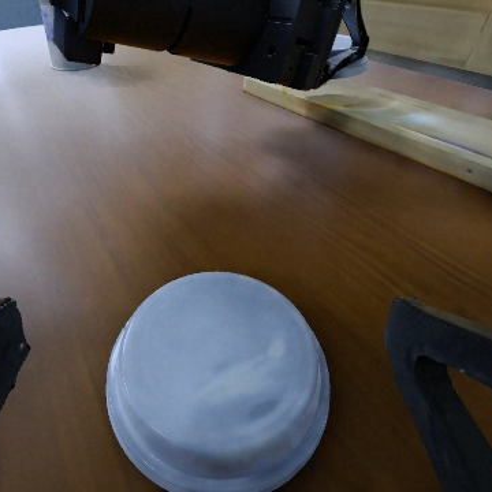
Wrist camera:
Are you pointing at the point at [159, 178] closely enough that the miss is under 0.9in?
Nope
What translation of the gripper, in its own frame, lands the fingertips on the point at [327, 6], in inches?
Roughly 2.8in to the right, 3.7in up and 6.7in forward.
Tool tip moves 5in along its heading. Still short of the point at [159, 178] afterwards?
Yep
